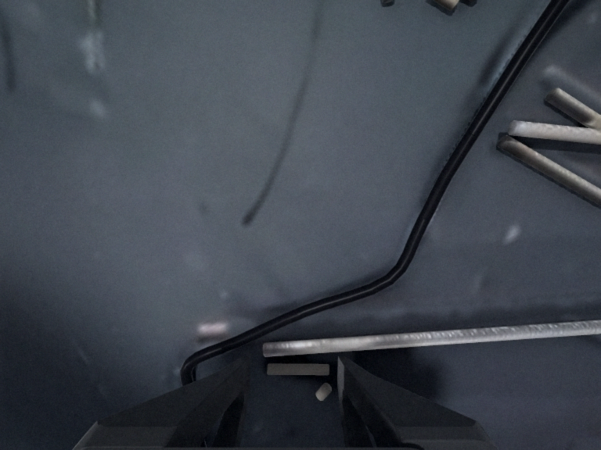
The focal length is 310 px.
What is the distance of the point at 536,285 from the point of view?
13.8 cm

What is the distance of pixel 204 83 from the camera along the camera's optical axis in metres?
0.125

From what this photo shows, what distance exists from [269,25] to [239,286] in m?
0.108

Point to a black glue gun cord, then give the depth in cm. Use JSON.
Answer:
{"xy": [527, 50], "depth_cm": 10.8}

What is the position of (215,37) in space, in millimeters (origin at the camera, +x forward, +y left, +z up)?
(123, 33, 74)

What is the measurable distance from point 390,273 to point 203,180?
0.088 m

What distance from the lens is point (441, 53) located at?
12.4 cm

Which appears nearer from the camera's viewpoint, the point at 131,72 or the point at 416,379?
the point at 131,72

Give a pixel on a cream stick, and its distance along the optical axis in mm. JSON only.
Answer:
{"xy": [517, 128], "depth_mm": 115}

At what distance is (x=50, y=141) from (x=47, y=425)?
0.435 ft

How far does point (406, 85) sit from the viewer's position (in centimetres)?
12.6

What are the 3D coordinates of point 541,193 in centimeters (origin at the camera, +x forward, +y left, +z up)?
(13.2, -10.2, 1.3)

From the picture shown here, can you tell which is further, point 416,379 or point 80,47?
point 416,379

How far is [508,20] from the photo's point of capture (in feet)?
0.400

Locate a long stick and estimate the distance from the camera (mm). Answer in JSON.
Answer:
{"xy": [308, 347], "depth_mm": 136}

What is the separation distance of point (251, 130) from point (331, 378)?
0.116 m

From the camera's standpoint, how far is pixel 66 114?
12.7cm

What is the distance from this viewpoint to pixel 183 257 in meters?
0.136

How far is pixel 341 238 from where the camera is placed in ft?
0.443
